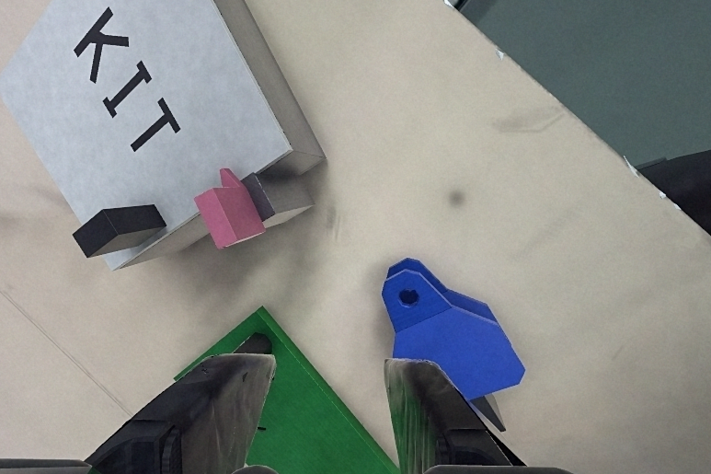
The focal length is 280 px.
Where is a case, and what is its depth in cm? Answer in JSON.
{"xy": [186, 148], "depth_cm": 12.5}
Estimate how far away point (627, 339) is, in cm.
14.5
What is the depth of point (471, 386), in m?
0.144
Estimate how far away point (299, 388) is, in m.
0.194
